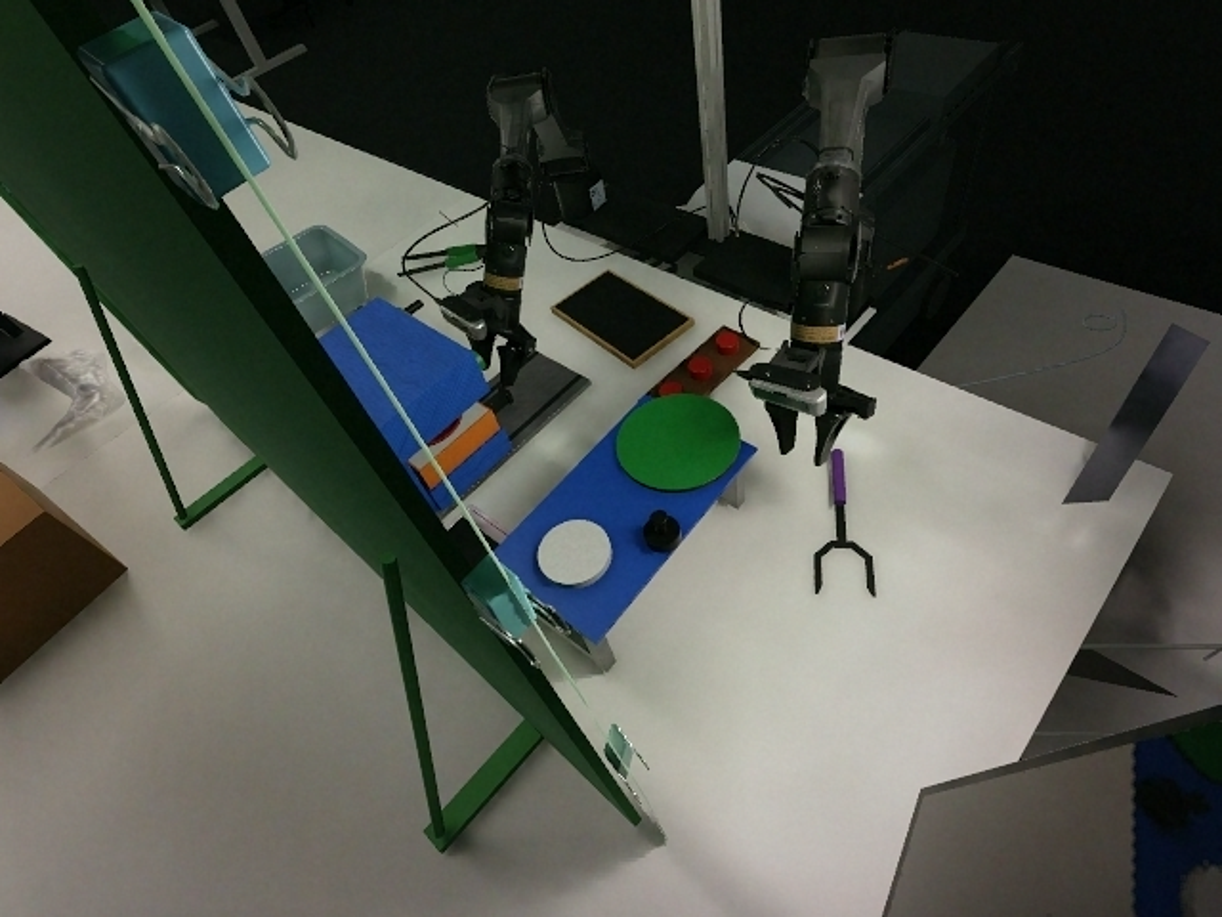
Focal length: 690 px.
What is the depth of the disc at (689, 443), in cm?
86.4
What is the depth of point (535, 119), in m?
1.03
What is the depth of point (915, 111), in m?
1.50
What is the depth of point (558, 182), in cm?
135.1
